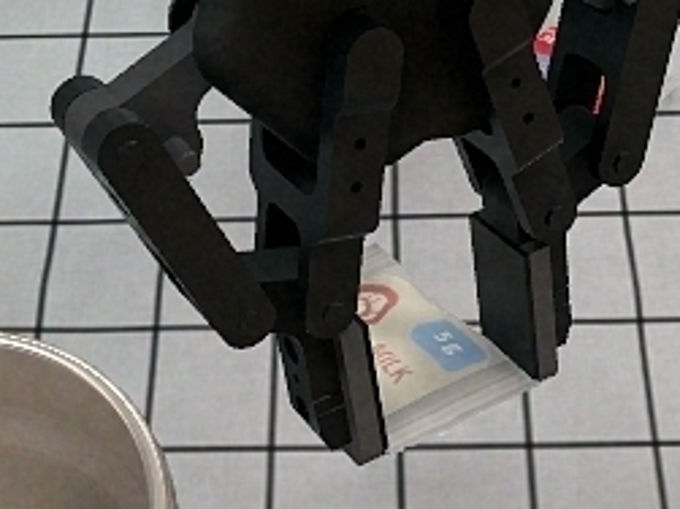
the point at (107, 323) depth: 0.558 m
depth reading for the point at (36, 25): 0.657 m
nearest pick (the point at (502, 245), the point at (36, 6)): the point at (502, 245)
